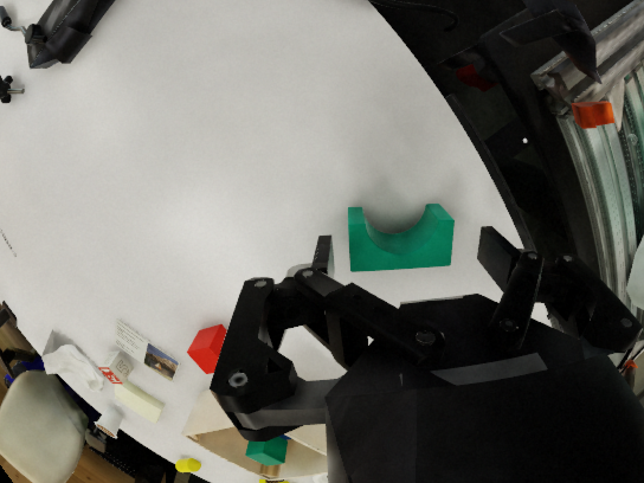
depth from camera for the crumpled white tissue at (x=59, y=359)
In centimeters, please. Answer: Approximately 28.6 centimeters.
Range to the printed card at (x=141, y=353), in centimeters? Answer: Approximately 27.3 centimeters.
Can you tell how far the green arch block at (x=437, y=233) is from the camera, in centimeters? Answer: Approximately 15.1 centimeters.
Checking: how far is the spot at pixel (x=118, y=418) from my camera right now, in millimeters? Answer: Approximately 369 millimeters.
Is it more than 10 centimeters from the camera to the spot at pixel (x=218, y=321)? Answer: Yes.
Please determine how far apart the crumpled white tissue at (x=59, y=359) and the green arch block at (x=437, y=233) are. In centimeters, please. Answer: Approximately 51.8 centimeters.
